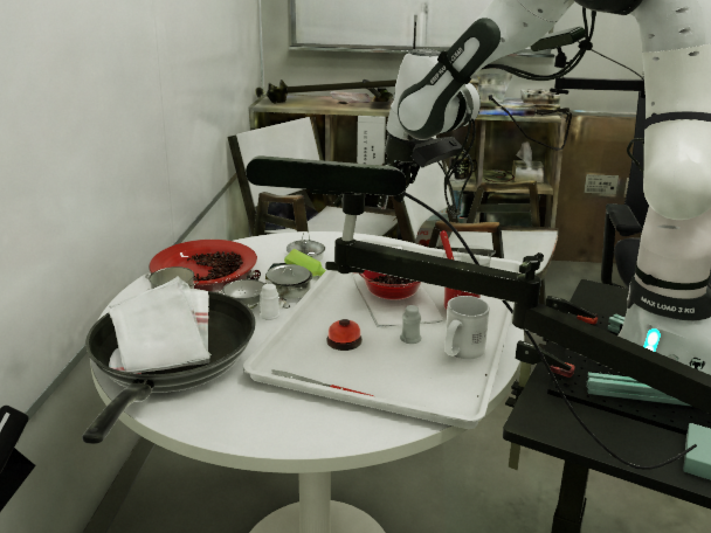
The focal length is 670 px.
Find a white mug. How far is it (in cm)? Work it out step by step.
Location: (463, 322)
Endpoints: (464, 358), (469, 295)
Apparent size = √((469 - 464)² + (358 - 295)²) = 63 px
Real size ≈ 12.4 cm
Depth = focal length · real size / apparent size = 670 · 12.4 / 63 = 131.9 cm
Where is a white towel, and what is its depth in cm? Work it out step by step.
Location: (173, 315)
Endpoints: (114, 326), (208, 323)
Apparent size = √((208 - 114)² + (326 - 323)²) = 94 px
Real size ≈ 16.9 cm
Depth = focal length · real size / apparent size = 670 · 16.9 / 94 = 120.5 cm
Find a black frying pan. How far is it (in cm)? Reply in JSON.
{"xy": [229, 346], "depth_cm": 133.8}
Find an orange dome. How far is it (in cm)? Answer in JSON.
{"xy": [343, 336], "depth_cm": 132.7}
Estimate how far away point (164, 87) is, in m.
2.043
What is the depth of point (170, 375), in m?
1.153
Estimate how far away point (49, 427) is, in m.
1.488
